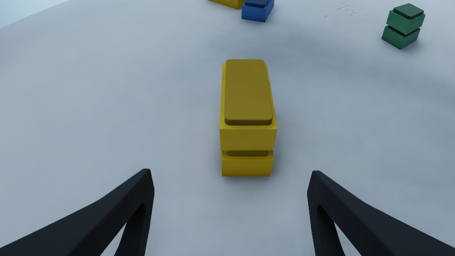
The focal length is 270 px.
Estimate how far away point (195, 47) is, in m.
0.29
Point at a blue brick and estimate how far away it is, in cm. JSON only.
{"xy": [264, 2], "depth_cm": 33.1}
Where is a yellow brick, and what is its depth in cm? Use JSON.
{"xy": [237, 117], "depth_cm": 14.5}
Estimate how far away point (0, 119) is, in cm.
20.6
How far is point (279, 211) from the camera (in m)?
0.15
